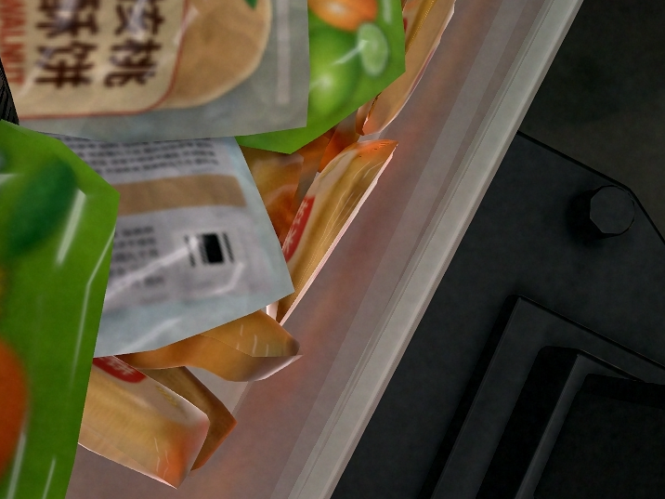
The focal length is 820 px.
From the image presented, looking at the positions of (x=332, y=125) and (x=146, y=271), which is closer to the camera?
(x=146, y=271)

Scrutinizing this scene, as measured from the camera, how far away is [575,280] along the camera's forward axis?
88.0 centimetres

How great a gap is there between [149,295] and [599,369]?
1.871 feet

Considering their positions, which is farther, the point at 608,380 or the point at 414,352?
the point at 414,352

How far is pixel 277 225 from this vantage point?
35.5 cm

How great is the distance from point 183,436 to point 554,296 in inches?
25.14

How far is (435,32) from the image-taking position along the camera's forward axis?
0.368m

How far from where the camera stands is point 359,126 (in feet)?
1.195

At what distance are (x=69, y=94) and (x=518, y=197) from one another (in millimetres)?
652

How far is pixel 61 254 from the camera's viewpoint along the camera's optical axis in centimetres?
16.2

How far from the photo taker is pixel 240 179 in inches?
12.58

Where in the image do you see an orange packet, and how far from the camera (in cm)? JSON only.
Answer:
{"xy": [321, 207], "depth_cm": 32.0}

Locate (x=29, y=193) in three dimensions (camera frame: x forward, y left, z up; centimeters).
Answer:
(16.2, 6.0, 1.1)

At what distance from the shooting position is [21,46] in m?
0.291

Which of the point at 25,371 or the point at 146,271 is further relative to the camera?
the point at 146,271

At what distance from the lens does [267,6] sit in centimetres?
30.2

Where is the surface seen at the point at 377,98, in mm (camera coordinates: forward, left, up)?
(347, -19, 63)

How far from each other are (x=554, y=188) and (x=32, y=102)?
0.682 meters
